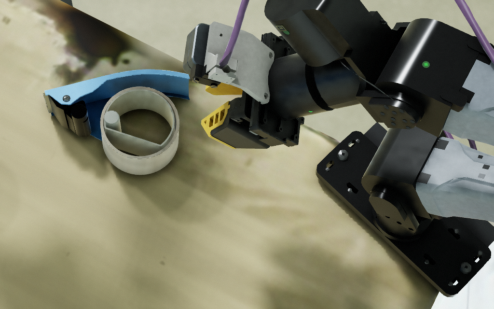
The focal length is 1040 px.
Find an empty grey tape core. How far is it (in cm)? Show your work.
Position in the image: (157, 159)
Endpoints: (139, 86), (139, 174)
Size in pixels = 174 − 86 = 88 px
Real size ≈ 9.4 cm
Depth = focal length × real size ÷ size in pixels = 1040 × 9.4 ÷ 88 = 111.1 cm
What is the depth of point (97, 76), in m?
1.166
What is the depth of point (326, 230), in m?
1.113
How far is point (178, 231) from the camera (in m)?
1.104
